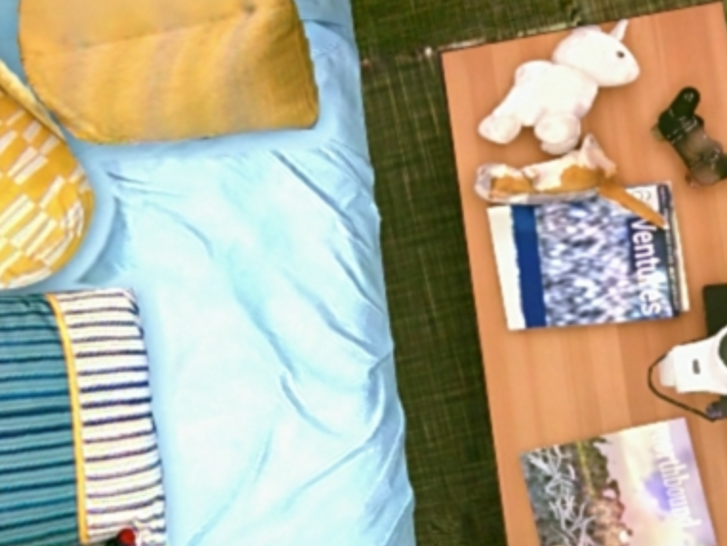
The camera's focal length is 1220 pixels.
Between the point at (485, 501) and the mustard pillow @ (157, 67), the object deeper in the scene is the point at (485, 501).
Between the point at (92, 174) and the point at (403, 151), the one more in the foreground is the point at (92, 174).
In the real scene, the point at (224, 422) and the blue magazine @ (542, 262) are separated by 0.6 m, point to point.
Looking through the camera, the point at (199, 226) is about 2.1 m away.
